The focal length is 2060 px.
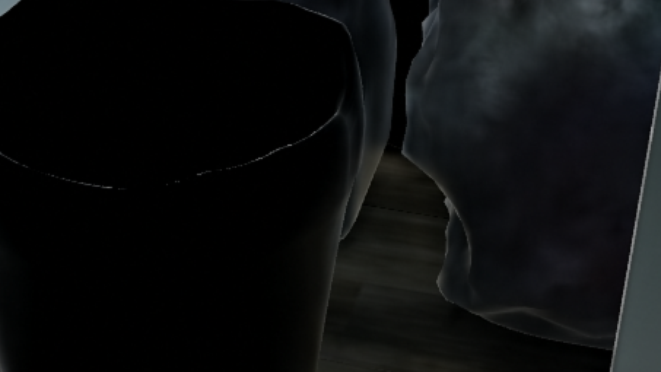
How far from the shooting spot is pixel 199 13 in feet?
4.35

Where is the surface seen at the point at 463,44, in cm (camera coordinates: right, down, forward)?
(8.5, -9.1, 132.7)

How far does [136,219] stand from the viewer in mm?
1142

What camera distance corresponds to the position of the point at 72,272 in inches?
45.93

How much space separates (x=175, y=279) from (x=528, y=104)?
289 millimetres

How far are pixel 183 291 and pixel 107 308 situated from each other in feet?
0.15

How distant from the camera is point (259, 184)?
1149 millimetres

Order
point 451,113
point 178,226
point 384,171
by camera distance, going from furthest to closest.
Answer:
point 384,171 → point 451,113 → point 178,226

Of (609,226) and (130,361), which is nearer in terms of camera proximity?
(130,361)

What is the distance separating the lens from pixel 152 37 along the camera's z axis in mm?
1337

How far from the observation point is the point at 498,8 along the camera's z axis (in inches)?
51.61

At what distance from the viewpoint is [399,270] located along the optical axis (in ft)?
5.07

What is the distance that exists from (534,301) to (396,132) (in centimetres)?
31.6

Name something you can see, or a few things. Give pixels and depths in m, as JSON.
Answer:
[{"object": "bin", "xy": [218, 142], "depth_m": 1.366}]

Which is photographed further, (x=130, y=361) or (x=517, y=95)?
(x=517, y=95)

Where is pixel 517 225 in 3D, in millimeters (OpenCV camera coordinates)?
(125, 26, 1377)

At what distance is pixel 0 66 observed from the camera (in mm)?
1284

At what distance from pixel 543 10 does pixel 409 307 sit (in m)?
0.30
